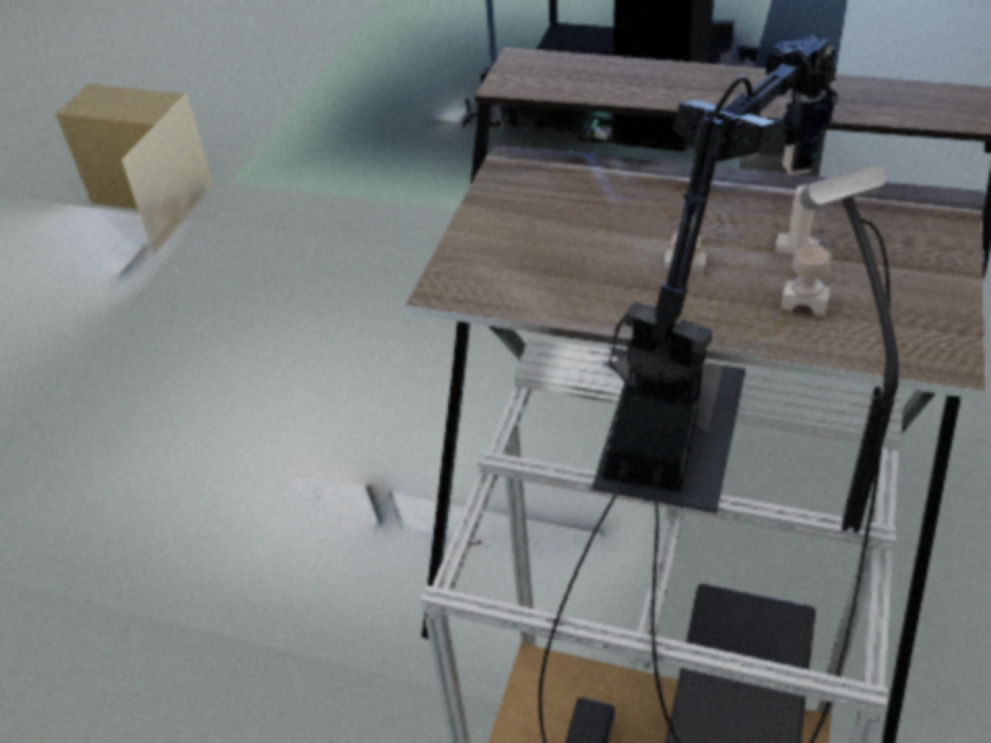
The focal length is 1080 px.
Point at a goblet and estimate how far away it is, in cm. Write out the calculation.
Pixel: (812, 265)
Edge pixels: (809, 296), (813, 243)
Span in pixels = √((813 − 809)² + (296 − 243)²) = 53 px
Real span ≈ 7.3 cm
Depth = focal length × real span / span in pixels = 1080 × 7.3 / 53 = 148.8 cm
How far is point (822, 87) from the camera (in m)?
1.433
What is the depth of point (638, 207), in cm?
172.3
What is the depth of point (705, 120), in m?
1.202
